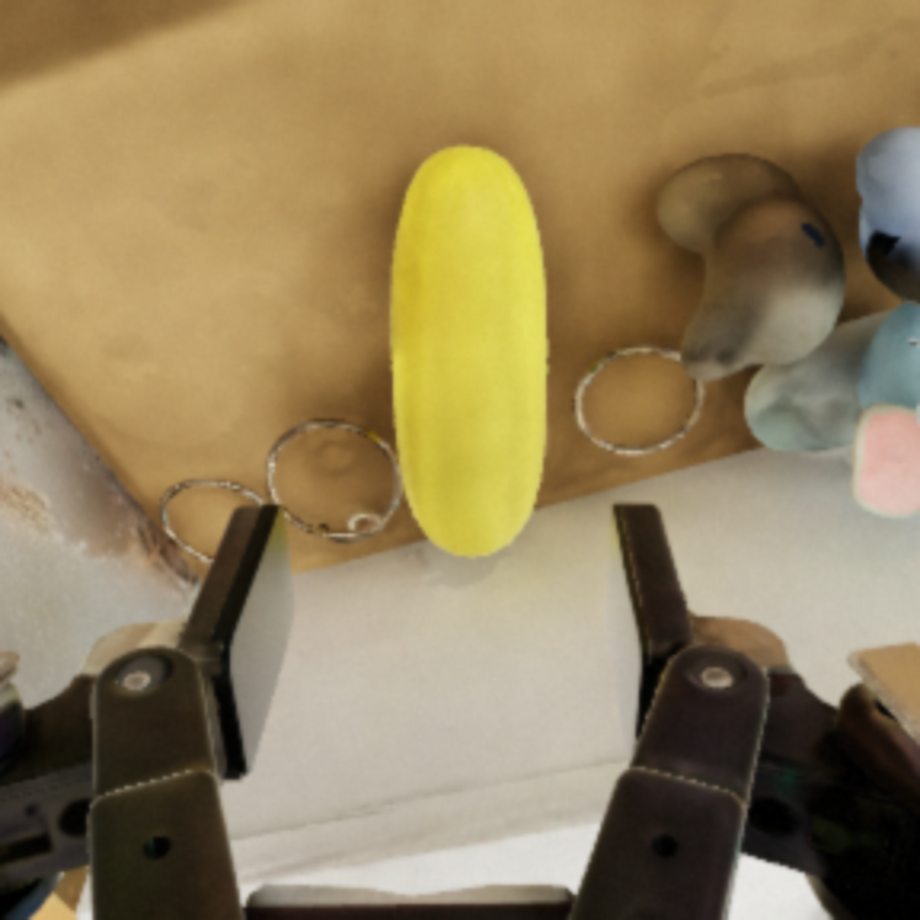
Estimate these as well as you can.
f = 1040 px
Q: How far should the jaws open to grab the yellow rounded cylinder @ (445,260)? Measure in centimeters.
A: about 3 centimeters
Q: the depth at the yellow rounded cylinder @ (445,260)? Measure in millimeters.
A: about 186 millimeters
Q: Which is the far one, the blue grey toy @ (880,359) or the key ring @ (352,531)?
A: the key ring
